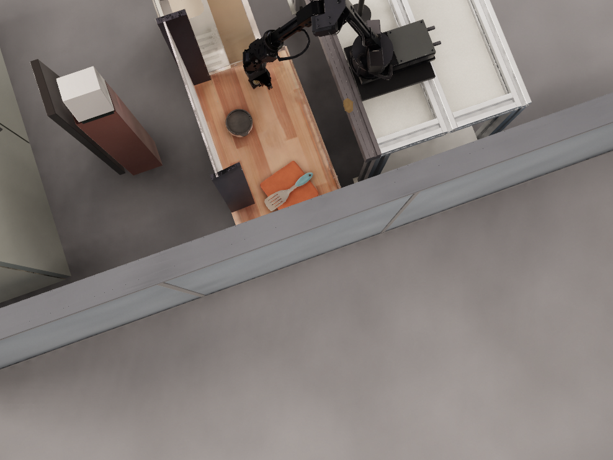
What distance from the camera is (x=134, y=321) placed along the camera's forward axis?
227.2cm

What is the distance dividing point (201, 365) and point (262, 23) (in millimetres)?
1125

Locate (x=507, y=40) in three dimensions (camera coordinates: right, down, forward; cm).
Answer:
(66.7, -62.7, 243.5)

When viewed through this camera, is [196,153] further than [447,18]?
Yes

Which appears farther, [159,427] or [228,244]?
[159,427]

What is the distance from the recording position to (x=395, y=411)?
2282mm

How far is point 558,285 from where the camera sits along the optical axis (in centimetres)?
233.3

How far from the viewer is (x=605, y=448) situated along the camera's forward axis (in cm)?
227.2

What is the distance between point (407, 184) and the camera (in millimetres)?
1586

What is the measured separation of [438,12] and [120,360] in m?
1.390

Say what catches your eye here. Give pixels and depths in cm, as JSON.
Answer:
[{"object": "orange cloth", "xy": [285, 175], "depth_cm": 182.5}, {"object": "round dark grey container", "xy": [234, 121], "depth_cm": 182.4}]

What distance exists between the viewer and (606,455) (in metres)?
2.269

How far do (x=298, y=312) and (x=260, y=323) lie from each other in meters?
0.121

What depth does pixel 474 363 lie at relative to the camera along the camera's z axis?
230.1 centimetres

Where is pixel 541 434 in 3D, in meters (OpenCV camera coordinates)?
(0.718, 0.622, 2.276)

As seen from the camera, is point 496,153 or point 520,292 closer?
point 496,153

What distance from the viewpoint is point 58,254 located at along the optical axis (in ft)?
7.313

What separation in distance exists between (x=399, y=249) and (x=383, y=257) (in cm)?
5.7
